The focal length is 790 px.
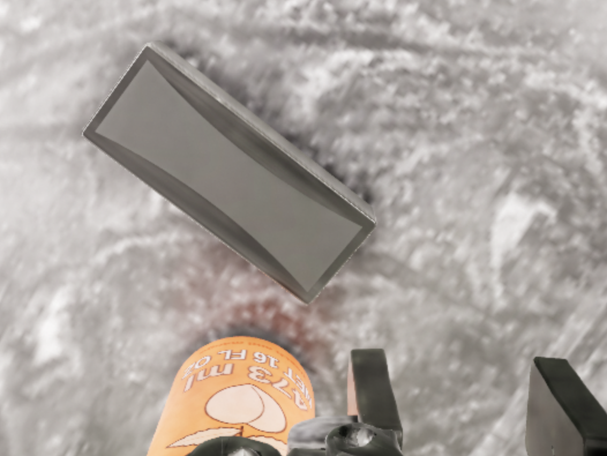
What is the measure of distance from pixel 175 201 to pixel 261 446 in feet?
0.690

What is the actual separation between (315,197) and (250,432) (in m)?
0.096

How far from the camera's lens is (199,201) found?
32.1 centimetres

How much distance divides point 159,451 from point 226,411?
2.8cm

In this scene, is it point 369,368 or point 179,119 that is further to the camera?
point 179,119

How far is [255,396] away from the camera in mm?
306

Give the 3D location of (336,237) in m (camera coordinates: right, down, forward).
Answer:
(0.013, 0.004, 0.324)

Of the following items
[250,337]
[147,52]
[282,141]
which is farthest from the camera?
[250,337]

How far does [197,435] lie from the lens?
276 millimetres

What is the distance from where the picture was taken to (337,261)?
1.073 feet

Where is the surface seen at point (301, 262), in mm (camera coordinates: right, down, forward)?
(-1, 14, 327)

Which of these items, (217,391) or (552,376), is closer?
(552,376)

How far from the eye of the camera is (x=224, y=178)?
12.52 inches

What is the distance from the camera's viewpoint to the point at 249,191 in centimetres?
31.9

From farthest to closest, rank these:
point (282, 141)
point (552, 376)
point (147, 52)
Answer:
point (282, 141) → point (147, 52) → point (552, 376)

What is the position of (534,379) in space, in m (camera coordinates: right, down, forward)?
(0.046, 0.030, 0.160)

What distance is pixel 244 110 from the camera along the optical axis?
0.327 m

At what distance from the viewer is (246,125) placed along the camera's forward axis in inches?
12.31

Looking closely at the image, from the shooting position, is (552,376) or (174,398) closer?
(552,376)

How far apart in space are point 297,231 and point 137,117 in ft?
0.257

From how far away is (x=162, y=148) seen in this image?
1.033ft

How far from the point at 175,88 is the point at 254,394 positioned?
123 mm

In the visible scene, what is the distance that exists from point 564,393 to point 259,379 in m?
0.188
